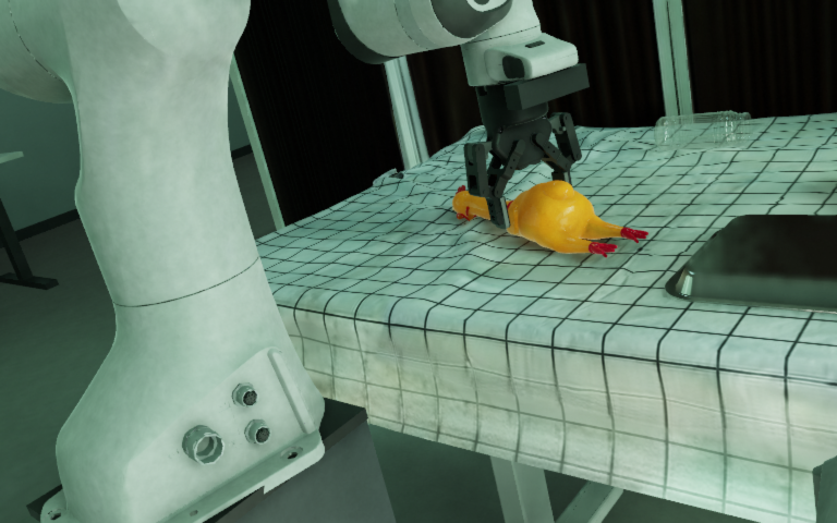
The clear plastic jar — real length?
I'd put the clear plastic jar at 13.2 cm.
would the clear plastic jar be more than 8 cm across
nope
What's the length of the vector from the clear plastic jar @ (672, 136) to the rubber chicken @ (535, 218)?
About 37.5 cm, straight-line.
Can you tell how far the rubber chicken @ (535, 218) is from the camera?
Estimated at 84.5 cm.
